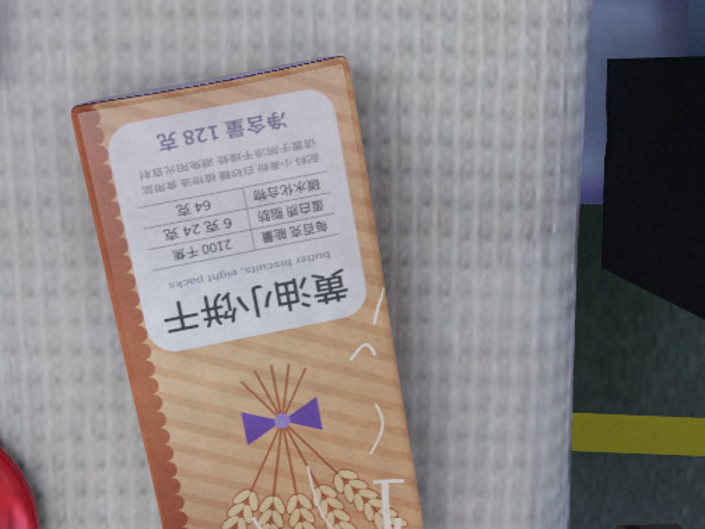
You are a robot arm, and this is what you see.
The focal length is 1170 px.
The orange cookie box @ x=207, y=349 is at a depth of 0.389 m.
The distance from the camera to the surface at x=575, y=13 is 0.438 m.
Measured point to point, the surface at x=575, y=13 and the orange cookie box @ x=207, y=349 are 0.184 m apart.
Straight-line distance, the surface at x=284, y=344 to the surface at x=59, y=507: 0.126 m.
The estimated distance from the surface at x=175, y=491 to the surface at x=691, y=295 is 0.368 m.
Along the camera's viewing axis, the surface at x=18, y=150 is 0.425 m out.
Out of the surface at x=175, y=491 and the surface at x=691, y=295, closest to the camera is the surface at x=175, y=491.
The vector from the surface at x=18, y=150 to the surface at x=335, y=414 has a length of 0.151 m.
